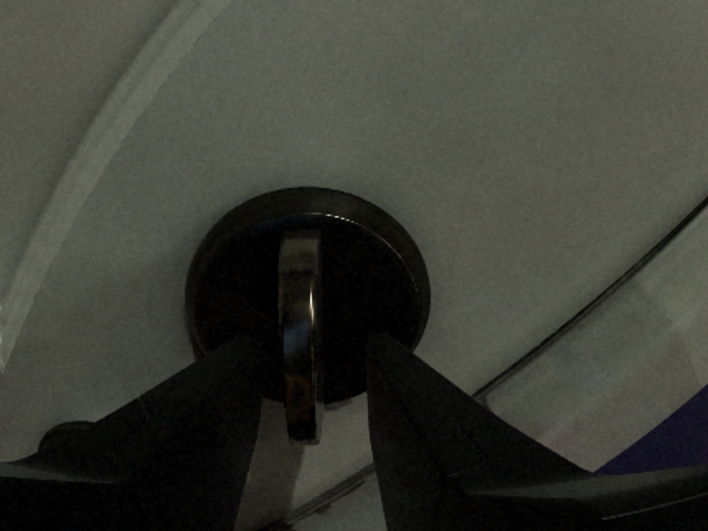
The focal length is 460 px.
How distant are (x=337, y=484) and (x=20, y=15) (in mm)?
183

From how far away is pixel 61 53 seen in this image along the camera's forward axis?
0.095m

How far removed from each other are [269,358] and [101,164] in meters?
0.065

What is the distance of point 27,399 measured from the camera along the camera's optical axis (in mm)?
127

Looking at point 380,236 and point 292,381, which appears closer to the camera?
point 292,381

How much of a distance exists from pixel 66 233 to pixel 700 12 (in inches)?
6.98

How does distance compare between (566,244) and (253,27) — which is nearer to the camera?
(253,27)

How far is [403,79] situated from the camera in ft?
0.303

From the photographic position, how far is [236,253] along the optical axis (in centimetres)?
9.9

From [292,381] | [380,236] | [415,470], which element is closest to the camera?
[415,470]

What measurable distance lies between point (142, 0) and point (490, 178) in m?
0.096

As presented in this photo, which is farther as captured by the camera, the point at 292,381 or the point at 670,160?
the point at 670,160

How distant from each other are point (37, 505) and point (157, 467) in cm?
2.0

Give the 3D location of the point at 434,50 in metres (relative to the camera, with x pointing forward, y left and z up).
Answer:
(0.089, -0.017, 0.046)

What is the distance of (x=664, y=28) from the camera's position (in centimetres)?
8.6

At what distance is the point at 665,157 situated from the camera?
10.2 cm

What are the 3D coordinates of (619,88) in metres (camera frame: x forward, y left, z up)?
(0.093, -0.065, 0.045)

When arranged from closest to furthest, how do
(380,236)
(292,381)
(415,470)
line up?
(415,470), (292,381), (380,236)

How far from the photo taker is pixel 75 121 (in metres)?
0.104

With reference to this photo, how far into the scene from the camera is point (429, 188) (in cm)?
10.4

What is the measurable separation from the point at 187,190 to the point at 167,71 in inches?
1.11

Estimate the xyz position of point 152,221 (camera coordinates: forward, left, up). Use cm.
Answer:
(10.3, 4.9, 1.1)

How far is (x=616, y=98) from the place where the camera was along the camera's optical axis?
0.095 metres
